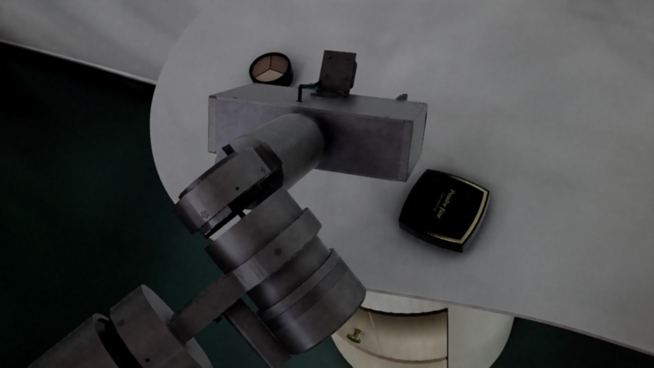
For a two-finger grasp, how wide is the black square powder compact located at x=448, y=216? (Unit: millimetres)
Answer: 71
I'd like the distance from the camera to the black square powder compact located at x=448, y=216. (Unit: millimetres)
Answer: 523
